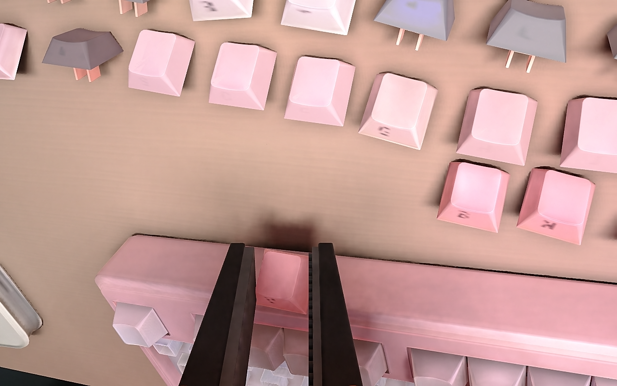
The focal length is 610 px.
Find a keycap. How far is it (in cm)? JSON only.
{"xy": [75, 45], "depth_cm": 19.0}
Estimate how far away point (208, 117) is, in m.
0.211
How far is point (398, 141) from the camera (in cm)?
17.3
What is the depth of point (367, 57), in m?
0.176
